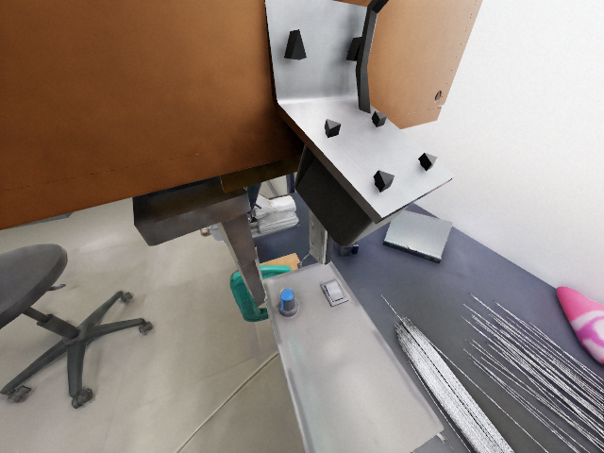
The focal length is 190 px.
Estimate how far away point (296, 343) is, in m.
0.13
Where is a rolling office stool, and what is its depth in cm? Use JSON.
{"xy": [37, 277], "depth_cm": 68.7}
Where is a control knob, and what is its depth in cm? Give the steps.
Pixel: (291, 303)
Opposite edges: (288, 288), (288, 318)
Apparent size = 318 - 288 = 30 px
Physical size ≈ 2.2 cm
Distance = focal length · physical size / apparent size = 190 · 2.2 / 30 = 13.9 cm
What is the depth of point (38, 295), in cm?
67.7
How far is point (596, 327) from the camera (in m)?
0.22
